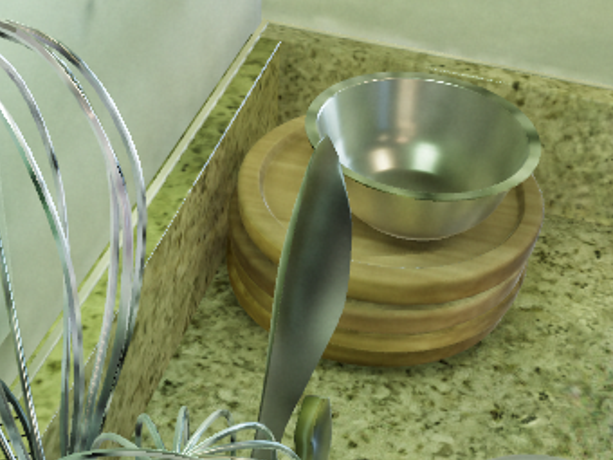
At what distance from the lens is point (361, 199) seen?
0.662 meters

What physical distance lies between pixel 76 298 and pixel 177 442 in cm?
4.5

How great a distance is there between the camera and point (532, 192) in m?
0.734

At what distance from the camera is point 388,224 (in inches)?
26.23

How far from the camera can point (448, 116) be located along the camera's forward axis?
741mm

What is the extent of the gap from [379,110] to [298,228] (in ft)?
1.226

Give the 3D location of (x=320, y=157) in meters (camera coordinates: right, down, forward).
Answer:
(0.004, -0.023, 0.382)

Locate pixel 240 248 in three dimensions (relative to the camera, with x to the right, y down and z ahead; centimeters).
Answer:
(-3.9, 1.1, 70.5)

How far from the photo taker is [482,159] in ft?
2.397

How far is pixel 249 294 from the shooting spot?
730 mm

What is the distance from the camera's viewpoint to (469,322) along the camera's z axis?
69.3 cm

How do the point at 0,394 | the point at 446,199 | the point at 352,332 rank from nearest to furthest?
the point at 0,394
the point at 446,199
the point at 352,332

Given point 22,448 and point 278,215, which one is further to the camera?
point 278,215

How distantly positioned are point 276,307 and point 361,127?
39.8 centimetres

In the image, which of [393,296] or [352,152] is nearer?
[393,296]

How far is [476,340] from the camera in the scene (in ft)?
2.386

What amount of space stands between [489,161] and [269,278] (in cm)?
15.8
